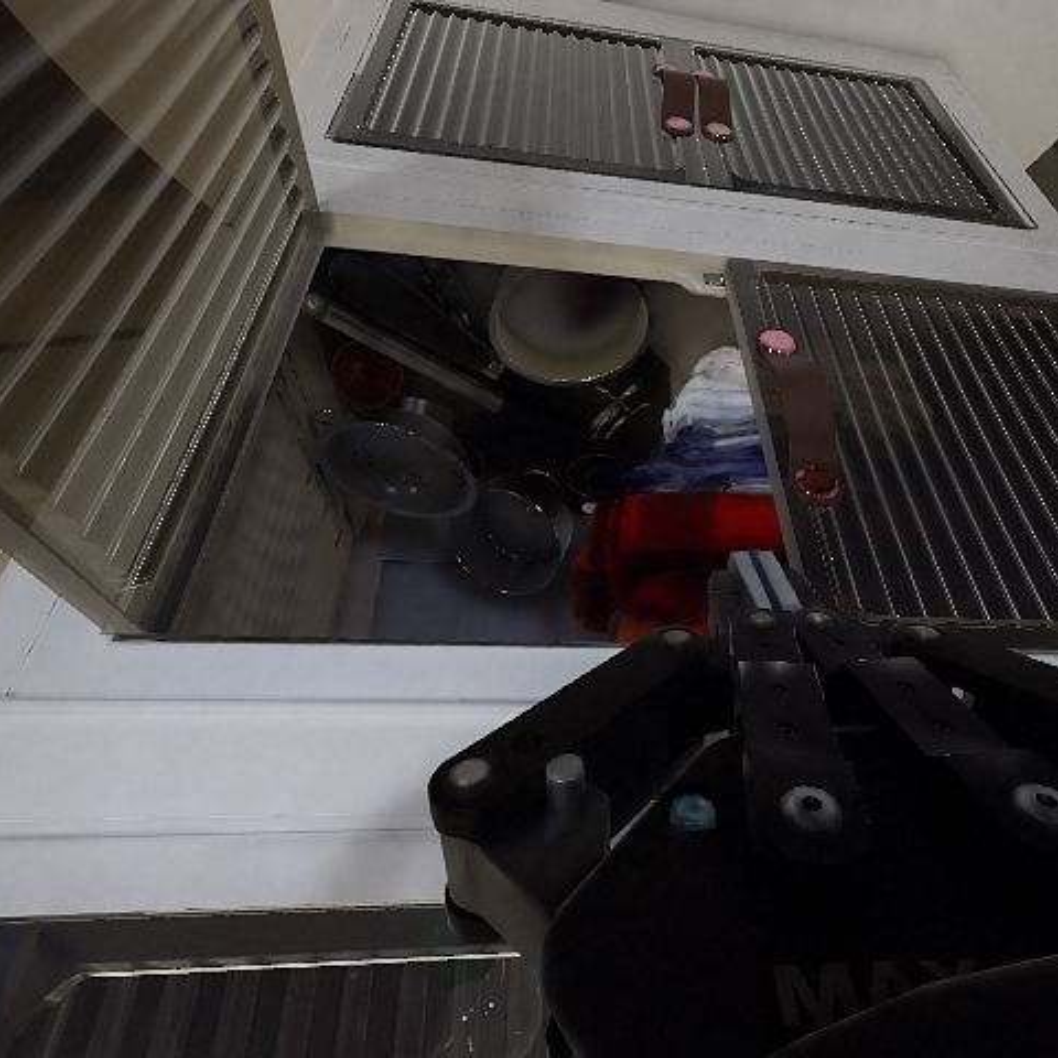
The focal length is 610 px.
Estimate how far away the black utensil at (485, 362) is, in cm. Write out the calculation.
Physical size ≈ 18.0 cm
Edge pixels: (332, 262), (584, 427)
Apparent size = sqrt((584 - 332)^2 + (427 - 262)^2) = 301 px
Distance from the camera = focal length * physical size / apparent size = 610 * 18.0 / 301 = 36.5 cm
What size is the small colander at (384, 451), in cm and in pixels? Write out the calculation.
Physical size ≈ 9.3 cm
Edge pixels: (315, 441), (469, 465)
Apparent size = sqrt((469 - 315)^2 + (465 - 441)^2) = 156 px
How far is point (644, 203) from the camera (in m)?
0.312
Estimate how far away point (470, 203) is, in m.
0.289
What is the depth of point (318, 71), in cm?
34.0
